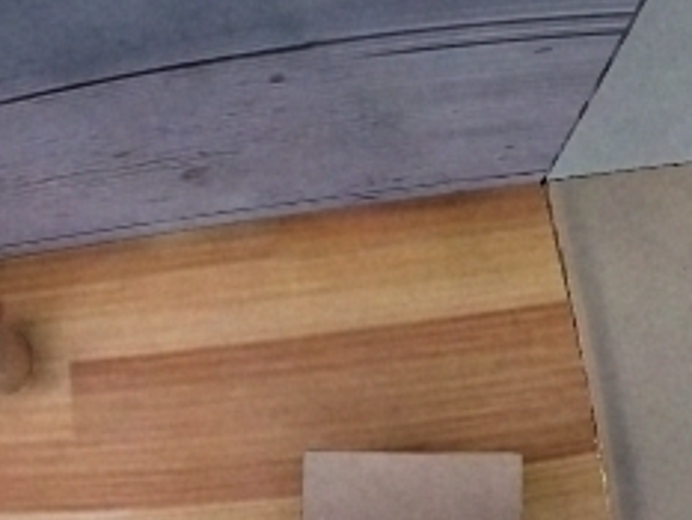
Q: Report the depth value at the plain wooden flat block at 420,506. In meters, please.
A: About 0.18 m.
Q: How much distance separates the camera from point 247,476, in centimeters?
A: 25 cm from the camera.
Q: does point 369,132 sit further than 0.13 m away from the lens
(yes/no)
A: yes
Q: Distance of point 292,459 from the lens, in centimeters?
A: It's roughly 25 cm from the lens.
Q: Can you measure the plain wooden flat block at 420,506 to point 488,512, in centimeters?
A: I get 2 cm.
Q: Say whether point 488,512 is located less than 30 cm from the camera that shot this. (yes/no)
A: yes
